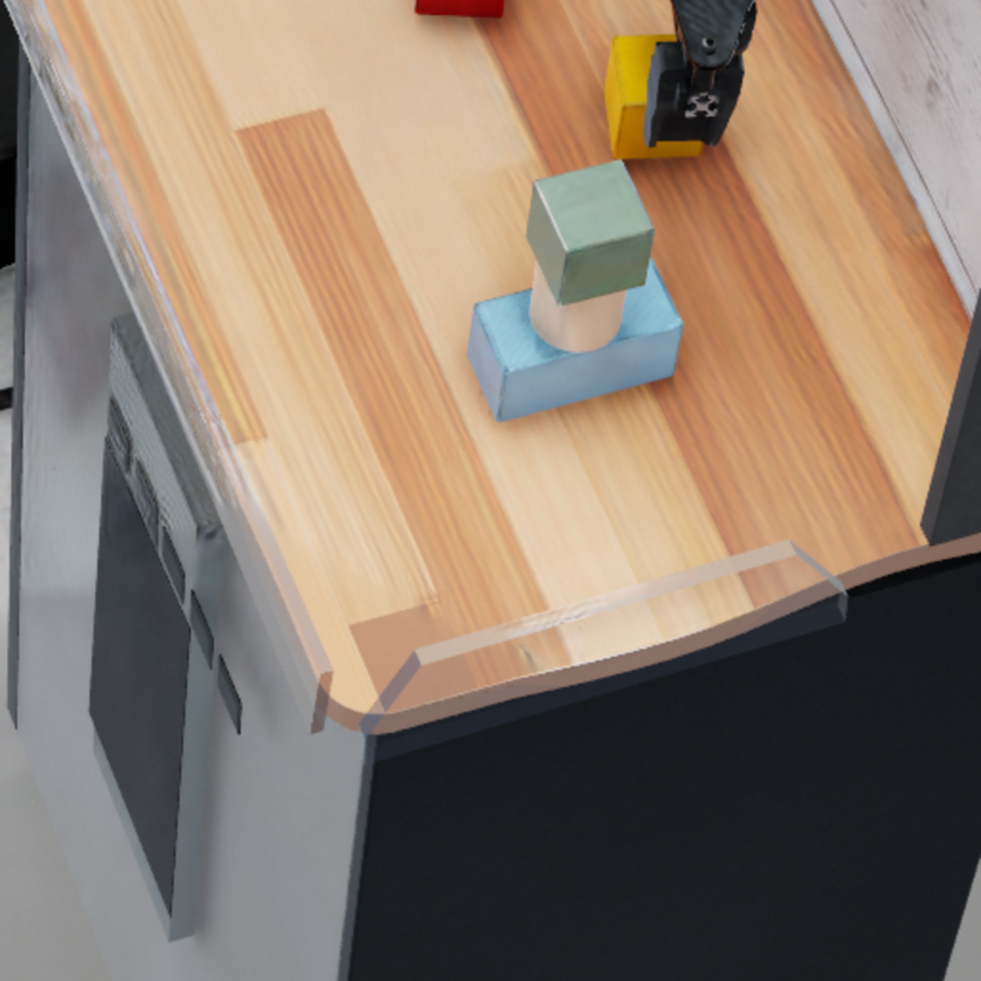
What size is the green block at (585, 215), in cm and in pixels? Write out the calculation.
Actual span ≈ 4.0 cm
Opposite edges: (574, 171), (605, 295)
Span in the image = √((605 − 574)² + (295 − 171)²) = 128 px
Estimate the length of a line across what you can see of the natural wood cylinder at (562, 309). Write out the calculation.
Actual span ≈ 2.9 cm
Opposite edges: (531, 299), (618, 328)
Span in the image = √((618 − 531)² + (328 − 299)²) = 92 px
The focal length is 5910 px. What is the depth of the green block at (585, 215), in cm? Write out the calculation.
Distance from the camera = focal length × actual span / span in the image = 5910 × 4.0 / 128 = 184.7 cm
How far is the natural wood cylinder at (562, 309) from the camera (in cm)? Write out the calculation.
Distance from the camera = focal length × actual span / span in the image = 5910 × 2.9 / 92 = 186.3 cm
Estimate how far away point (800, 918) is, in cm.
203.3
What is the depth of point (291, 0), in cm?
195.4
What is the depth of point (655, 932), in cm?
200.2
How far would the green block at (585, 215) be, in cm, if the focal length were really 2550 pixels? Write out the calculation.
Distance from the camera = focal length × actual span / span in the image = 2550 × 4.0 / 128 = 79.7 cm
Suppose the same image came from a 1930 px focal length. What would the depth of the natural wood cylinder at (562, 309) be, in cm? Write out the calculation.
Distance from the camera = focal length × actual span / span in the image = 1930 × 2.9 / 92 = 60.8 cm
